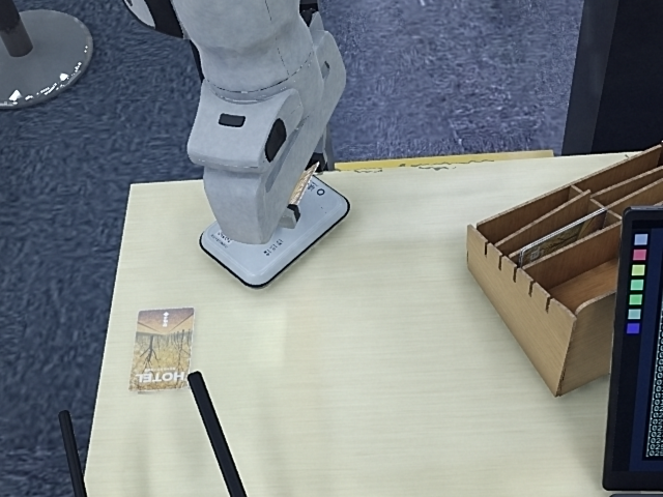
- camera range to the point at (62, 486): 1.59 metres
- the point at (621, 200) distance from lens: 0.81 metres
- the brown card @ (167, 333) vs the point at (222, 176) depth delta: 0.14 metres
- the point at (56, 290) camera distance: 1.83 metres
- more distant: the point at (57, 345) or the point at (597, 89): The point at (57, 345)
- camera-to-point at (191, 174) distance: 1.97 metres
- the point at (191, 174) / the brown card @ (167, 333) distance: 1.13 metres
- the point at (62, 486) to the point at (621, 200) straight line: 1.13 metres
